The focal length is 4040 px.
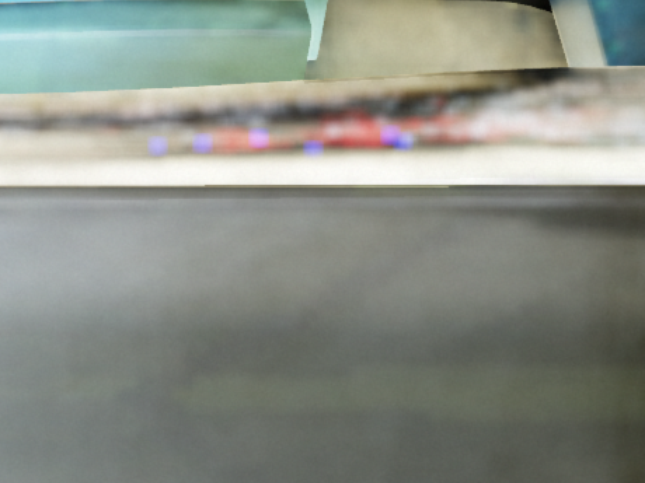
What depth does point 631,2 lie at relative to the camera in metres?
0.447

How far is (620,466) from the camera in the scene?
38.4 centimetres

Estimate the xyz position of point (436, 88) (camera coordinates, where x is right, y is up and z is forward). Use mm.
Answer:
(11, 14, 383)

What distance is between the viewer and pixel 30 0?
17.47 inches

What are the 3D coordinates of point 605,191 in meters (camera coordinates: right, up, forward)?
(0.026, 0.005, 0.373)

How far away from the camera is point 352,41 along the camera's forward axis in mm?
463

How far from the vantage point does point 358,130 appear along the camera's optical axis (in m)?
0.379

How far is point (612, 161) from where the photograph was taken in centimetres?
37.8

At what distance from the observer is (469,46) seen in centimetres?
46.4

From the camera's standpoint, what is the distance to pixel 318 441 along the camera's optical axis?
380mm

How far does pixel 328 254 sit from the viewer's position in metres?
0.372

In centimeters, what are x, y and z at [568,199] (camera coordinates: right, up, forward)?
(2.3, 0.4, 37.2)
